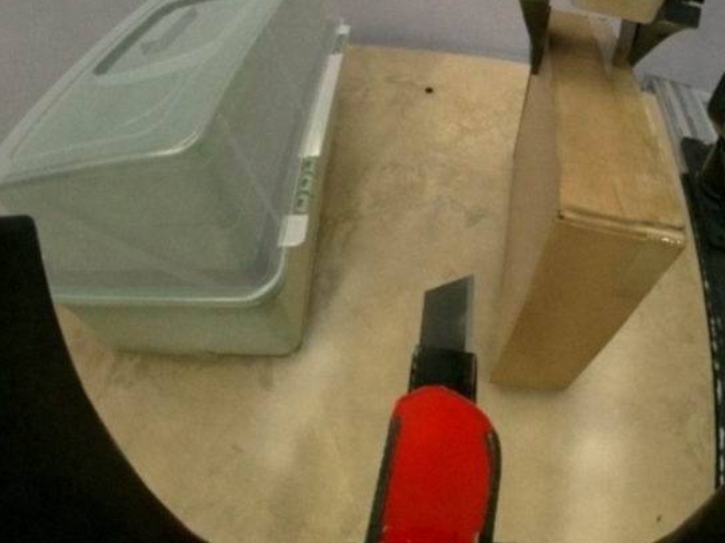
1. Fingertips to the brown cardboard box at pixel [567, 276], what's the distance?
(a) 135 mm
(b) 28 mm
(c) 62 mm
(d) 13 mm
(a) 135 mm
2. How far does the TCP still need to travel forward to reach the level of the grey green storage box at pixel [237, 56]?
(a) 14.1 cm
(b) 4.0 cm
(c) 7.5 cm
(a) 14.1 cm
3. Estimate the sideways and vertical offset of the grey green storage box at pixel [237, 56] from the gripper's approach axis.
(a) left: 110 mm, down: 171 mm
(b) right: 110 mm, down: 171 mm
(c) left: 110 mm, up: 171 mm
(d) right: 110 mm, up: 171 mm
(c) left: 110 mm, up: 171 mm
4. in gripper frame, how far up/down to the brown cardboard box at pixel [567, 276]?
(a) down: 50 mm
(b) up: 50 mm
(b) up: 50 mm
